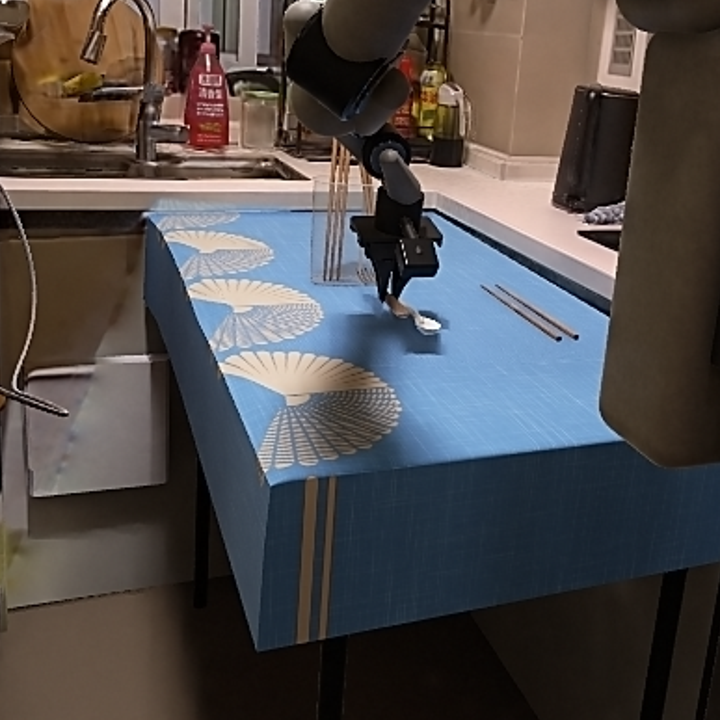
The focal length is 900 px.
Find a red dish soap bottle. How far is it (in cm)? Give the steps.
Position in the image: (213, 121)
Endpoints: (206, 24), (206, 145)
Size in the image = 145 - 24 = 121 px
Real size ≈ 26.9 cm
Distance = focal length · real size / size in the image = 900 · 26.9 / 121 = 200.1 cm
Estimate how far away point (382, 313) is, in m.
1.16
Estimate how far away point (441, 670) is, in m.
1.62
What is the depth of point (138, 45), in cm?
199.3
